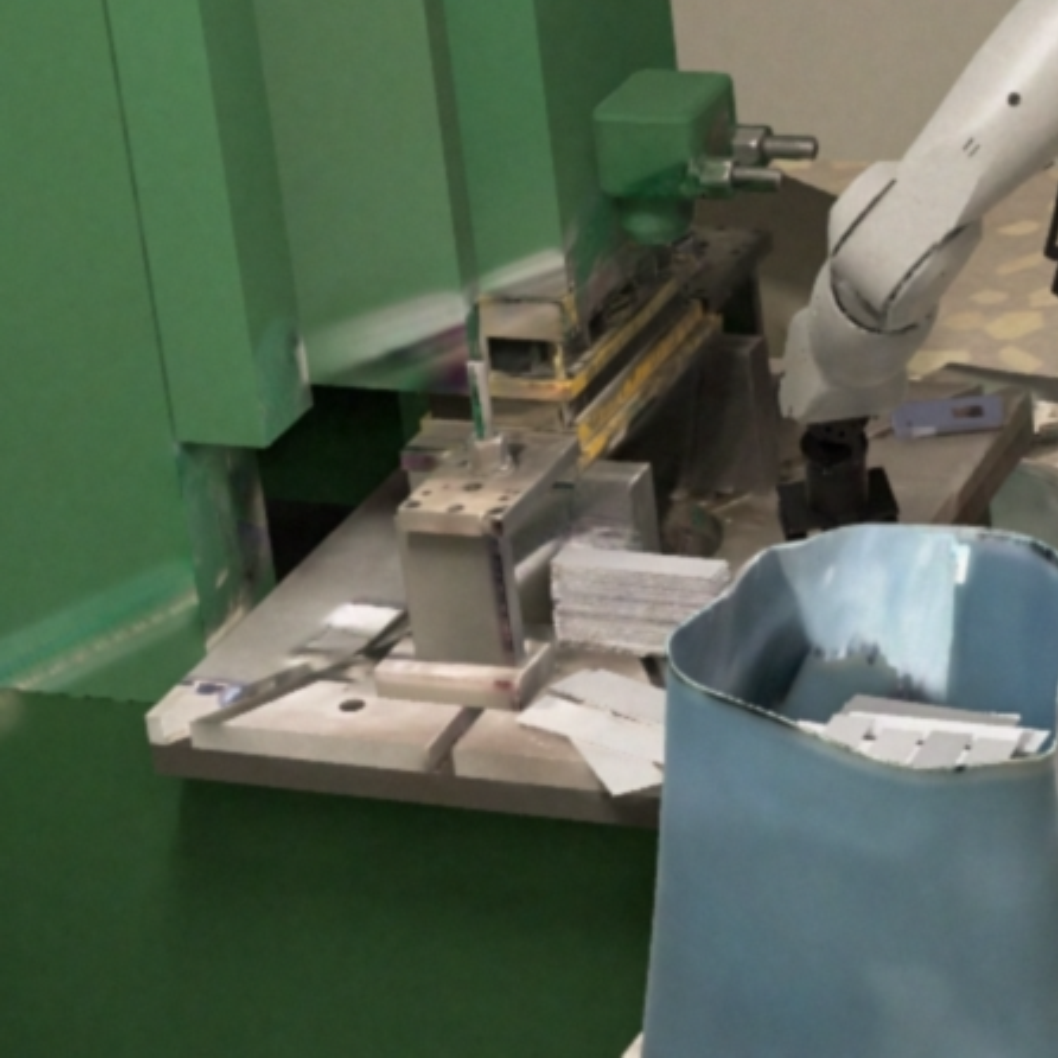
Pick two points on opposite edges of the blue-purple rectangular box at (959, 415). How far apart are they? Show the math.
Actual span ≈ 11.4 cm
Endpoints: (890, 422), (1002, 412)
Span in pixels = √((1002 − 890)² + (422 − 412)²) = 112 px
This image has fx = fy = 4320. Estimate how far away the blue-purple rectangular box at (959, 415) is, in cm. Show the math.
Distance from the camera = focal length × actual span ÷ span in pixels = 4320 × 11.4 ÷ 112 = 439.7 cm
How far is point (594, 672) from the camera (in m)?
3.92
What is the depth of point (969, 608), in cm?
361.1
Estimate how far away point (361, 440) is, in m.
4.42
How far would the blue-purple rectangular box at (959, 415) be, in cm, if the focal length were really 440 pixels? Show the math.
Distance from the camera = focal length × actual span ÷ span in pixels = 440 × 11.4 ÷ 112 = 44.8 cm
